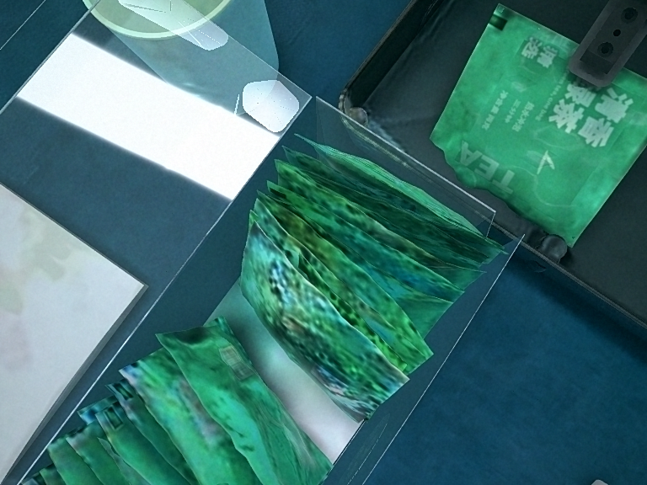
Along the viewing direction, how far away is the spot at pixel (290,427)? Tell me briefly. Looking through the camera, the spot at pixel (290,427) is about 0.272 m away.
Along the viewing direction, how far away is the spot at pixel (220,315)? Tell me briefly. Looking through the camera, the spot at pixel (220,315) is about 0.307 m away.
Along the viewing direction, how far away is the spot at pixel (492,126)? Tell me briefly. Looking through the camera, the spot at pixel (492,126) is about 0.287 m away.
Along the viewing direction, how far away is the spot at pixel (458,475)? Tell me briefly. Looking through the camera, the spot at pixel (458,475) is about 0.285 m away.
